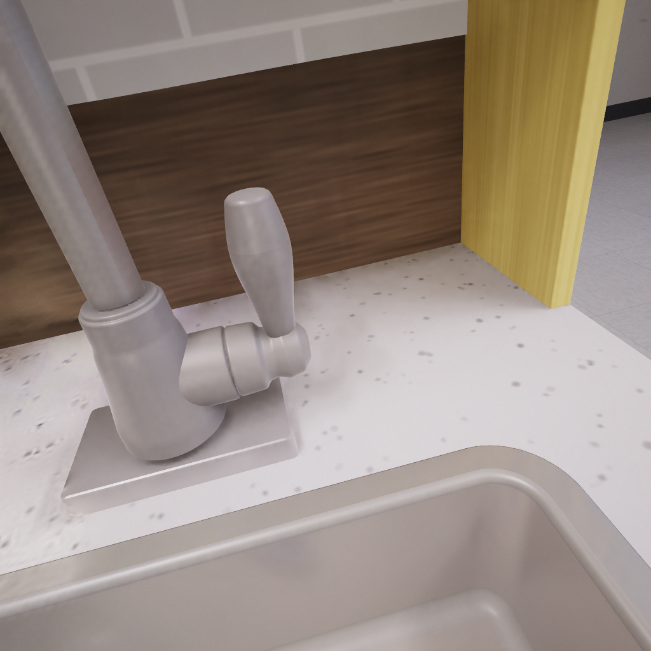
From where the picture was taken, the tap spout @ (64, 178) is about 122 millimeters away.
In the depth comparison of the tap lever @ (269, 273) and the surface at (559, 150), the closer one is the tap lever @ (269, 273).
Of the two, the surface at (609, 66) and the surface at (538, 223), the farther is the surface at (538, 223).
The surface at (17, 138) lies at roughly 115 millimeters from the camera.
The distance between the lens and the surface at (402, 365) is 215 millimeters.
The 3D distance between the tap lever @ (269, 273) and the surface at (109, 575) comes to 114 millimeters.
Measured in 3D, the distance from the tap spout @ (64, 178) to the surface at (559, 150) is 202 millimeters.
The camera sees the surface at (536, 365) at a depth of 201 millimeters.
